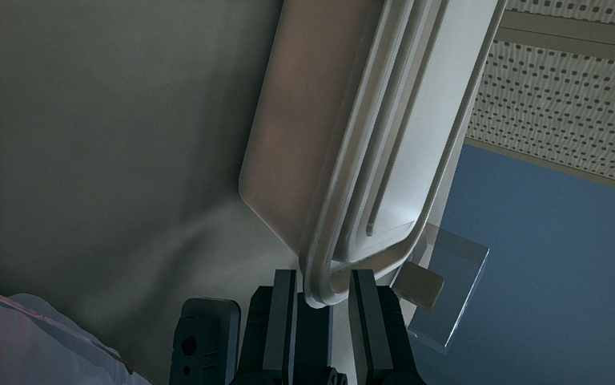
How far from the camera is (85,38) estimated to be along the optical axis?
0.10 m

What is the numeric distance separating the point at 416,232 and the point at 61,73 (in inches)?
7.22

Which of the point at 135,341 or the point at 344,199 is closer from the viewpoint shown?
the point at 344,199

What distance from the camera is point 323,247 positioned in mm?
130

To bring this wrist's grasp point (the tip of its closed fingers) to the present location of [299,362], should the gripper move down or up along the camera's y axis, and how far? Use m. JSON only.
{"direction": "down", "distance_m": 0.058}

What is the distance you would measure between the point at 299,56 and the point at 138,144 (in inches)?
2.52

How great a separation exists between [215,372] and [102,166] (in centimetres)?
7.7

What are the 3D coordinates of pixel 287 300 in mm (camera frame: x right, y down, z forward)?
(-6, 32, 122)

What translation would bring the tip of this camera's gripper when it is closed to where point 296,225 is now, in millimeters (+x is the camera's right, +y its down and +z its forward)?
(-9, -24, 11)

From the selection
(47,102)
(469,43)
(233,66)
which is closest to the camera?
(47,102)

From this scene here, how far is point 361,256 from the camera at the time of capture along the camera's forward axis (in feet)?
0.53

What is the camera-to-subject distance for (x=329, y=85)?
0.452 ft

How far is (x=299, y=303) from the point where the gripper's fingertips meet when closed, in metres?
0.10

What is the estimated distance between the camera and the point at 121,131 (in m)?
0.12

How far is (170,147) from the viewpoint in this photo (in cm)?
13.9

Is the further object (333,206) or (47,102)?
(333,206)

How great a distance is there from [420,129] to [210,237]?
9.5cm

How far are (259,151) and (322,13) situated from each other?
0.184 feet

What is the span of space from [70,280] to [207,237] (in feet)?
0.18

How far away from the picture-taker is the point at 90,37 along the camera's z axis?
10.5 cm

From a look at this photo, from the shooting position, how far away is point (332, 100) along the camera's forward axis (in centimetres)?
13.6

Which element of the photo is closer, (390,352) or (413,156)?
(390,352)

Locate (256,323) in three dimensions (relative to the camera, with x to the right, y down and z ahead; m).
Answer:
(-0.015, 0.038, 0.120)

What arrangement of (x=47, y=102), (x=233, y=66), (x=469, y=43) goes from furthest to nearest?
1. (x=469, y=43)
2. (x=233, y=66)
3. (x=47, y=102)

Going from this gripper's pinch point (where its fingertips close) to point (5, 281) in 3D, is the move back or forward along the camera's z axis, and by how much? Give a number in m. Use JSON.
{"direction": "back", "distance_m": 0.026}

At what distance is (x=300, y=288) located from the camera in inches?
10.55

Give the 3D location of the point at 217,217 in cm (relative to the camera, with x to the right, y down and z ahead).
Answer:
(-3.8, 1.1, 17.2)
